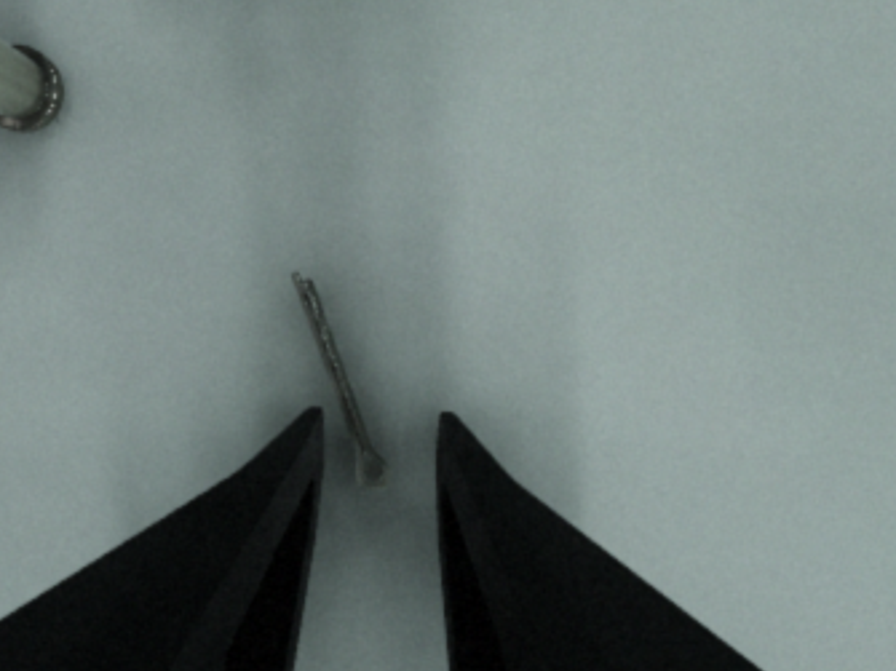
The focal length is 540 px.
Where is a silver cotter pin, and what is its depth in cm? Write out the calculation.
Pixel: (332, 354)
Endpoints: (311, 281), (378, 491)
Apparent size = sqrt((378 - 311)^2 + (491 - 281)^2) = 220 px
Actual size ≈ 4.9 cm
Depth = focal length * actual size / apparent size = 540 * 4.9 / 220 = 12.0 cm
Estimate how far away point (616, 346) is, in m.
0.12
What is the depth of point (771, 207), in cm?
12.1
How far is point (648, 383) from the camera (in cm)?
12.2
